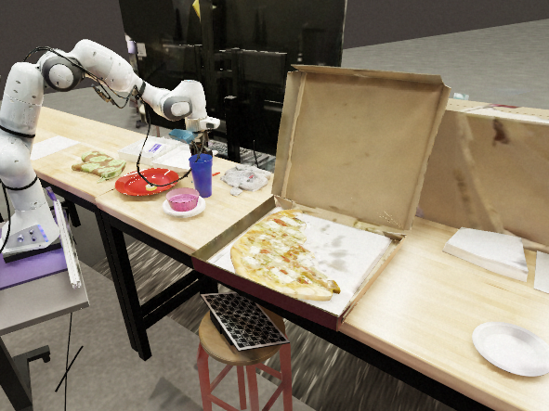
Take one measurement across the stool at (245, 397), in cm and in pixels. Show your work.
Physical size ≈ 35.9 cm
Edges: (201, 399), (291, 396)
Size in the image = √((291 − 201)² + (399 − 396)²) = 90 px
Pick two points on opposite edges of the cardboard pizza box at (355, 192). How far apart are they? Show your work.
Physical size ≈ 50.9 cm
Edges: (276, 150), (413, 222)
Size in the image = √((413 − 276)² + (222 − 150)²) = 155 px
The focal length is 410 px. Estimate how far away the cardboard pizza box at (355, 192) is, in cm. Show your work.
Depth = focal length × physical size / size in the image = 410 × 50.9 / 155 = 134.6 cm
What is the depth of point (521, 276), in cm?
107.7
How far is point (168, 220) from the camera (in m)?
1.442
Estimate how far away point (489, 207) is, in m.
1.214
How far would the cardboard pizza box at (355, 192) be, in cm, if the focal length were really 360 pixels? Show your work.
Depth = focal length × physical size / size in the image = 360 × 50.9 / 155 = 118.2 cm
